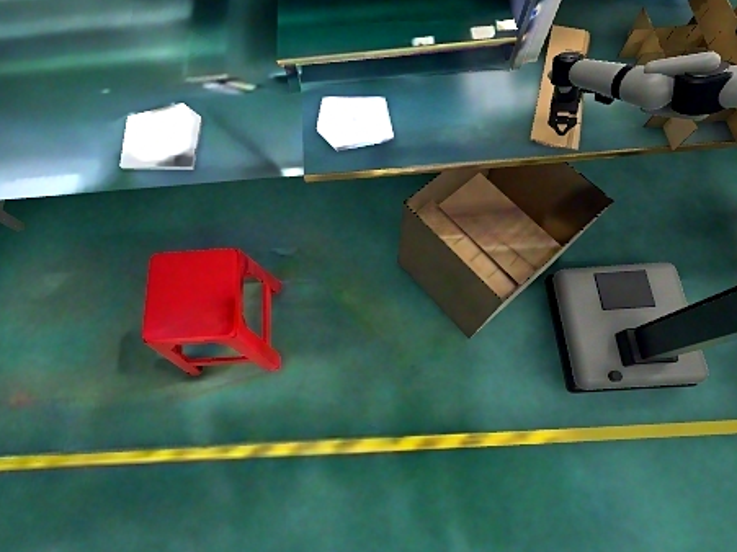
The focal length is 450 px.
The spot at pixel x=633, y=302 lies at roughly 6 feet from the camera.
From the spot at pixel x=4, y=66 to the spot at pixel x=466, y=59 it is 5 feet.
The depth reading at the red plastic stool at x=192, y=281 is 5 feet.
